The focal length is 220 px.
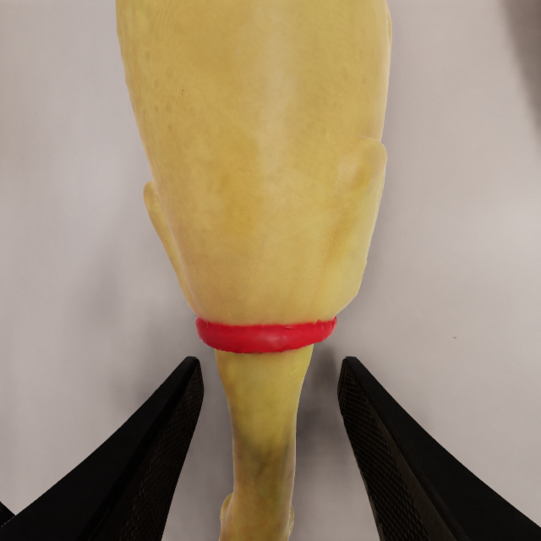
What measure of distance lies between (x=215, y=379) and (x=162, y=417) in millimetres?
77

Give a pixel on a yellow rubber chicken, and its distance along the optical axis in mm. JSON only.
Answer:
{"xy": [275, 193], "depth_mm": 49}

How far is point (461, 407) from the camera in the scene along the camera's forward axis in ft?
0.293

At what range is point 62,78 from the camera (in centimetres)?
18.7

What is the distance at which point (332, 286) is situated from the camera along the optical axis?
0.203 feet

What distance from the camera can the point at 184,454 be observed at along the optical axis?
0.076 meters

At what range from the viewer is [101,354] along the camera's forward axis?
0.565 ft

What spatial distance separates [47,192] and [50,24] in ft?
0.487

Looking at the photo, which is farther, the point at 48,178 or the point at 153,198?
the point at 48,178

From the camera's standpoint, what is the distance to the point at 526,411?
0.270 ft

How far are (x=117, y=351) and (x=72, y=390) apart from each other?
0.236 ft

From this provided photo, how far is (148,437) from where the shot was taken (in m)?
0.055

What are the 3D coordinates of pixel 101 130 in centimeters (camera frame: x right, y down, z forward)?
(-13.2, -11.0, 16.9)

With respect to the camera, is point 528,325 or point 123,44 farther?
point 528,325

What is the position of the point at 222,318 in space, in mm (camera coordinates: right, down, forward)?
(-14, 14, 63)

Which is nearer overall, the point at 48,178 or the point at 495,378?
the point at 495,378

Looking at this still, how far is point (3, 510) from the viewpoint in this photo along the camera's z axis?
0.448 metres

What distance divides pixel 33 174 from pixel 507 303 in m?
0.356
